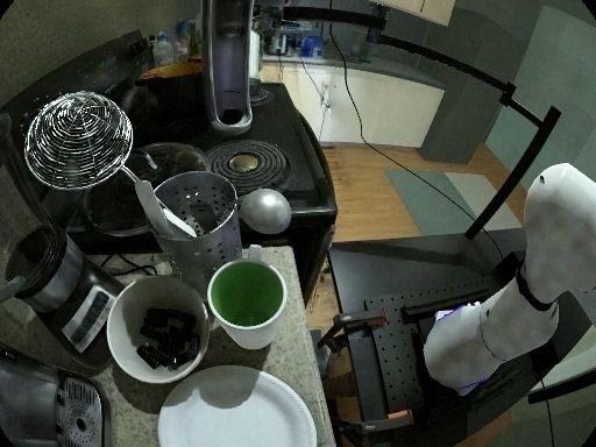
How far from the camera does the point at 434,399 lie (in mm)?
342

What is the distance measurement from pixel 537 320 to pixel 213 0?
0.790m

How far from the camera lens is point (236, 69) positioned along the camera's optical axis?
581mm

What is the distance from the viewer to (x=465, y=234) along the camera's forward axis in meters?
0.661

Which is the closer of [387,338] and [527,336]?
[527,336]

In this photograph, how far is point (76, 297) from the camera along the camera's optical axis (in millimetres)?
246

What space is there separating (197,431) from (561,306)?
92.9 cm

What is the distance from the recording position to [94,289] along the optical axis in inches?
10.53

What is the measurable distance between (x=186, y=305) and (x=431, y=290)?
50.9 cm

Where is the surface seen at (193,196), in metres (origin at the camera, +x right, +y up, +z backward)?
(-0.158, 0.041, -0.353)

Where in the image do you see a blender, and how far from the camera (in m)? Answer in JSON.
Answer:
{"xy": [90, 343], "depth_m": 0.243}

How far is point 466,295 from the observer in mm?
476

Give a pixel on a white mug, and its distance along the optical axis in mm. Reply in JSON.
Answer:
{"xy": [236, 300], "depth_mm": 336}

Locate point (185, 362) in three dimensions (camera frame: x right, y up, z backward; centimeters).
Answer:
(-16.3, -20.2, -29.7)

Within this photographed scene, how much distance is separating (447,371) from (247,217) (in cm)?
41.1

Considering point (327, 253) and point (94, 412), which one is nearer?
point (94, 412)

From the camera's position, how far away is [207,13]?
15.58 inches

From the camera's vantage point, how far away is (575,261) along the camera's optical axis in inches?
5.17

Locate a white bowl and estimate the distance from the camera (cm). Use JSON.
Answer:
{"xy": [128, 327], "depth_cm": 29.3}

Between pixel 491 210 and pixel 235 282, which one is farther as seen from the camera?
pixel 491 210

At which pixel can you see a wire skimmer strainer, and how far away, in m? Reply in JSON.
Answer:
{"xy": [63, 98], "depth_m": 0.177}
